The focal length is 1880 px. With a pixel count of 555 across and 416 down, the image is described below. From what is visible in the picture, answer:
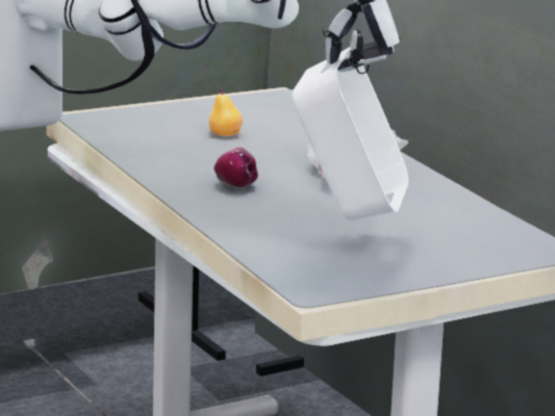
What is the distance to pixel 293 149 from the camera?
13.021 ft

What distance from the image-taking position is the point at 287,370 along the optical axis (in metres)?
4.79

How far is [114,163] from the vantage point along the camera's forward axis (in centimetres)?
384.2

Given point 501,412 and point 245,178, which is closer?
point 245,178

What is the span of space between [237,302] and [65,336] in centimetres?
52.5

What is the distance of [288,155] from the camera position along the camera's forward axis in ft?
12.89

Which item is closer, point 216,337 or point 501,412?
point 501,412

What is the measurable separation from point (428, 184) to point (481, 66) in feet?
1.12

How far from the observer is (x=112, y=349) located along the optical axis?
15.989 feet

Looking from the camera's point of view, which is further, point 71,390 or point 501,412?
point 71,390

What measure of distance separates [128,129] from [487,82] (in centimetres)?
77.5

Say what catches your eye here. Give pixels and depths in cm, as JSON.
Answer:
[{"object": "yellow-orange pear", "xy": [219, 123], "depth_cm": 401.0}, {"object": "red apple", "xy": [230, 169], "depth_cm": 367.9}, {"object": "white box", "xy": [361, 165], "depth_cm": 329.8}]

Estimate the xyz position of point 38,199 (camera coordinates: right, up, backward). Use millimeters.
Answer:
(-582, 22, -4577)

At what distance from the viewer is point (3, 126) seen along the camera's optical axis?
3371 millimetres

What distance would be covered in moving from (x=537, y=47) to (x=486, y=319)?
641mm

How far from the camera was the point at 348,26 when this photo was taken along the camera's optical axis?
3.31 m

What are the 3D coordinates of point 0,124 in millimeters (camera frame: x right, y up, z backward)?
(-494, 150, -3365)

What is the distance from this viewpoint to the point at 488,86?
3961 millimetres
